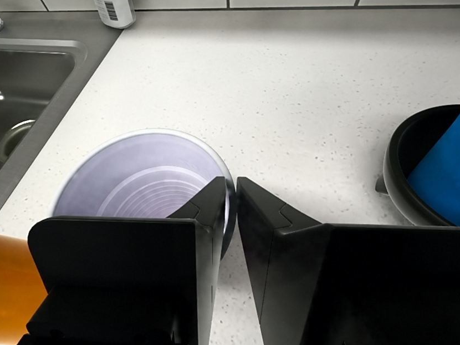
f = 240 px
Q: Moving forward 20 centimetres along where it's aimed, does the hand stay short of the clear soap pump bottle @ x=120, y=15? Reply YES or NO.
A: YES
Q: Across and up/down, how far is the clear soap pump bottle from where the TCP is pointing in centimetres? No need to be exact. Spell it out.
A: eighteen centimetres to the left / thirteen centimetres up
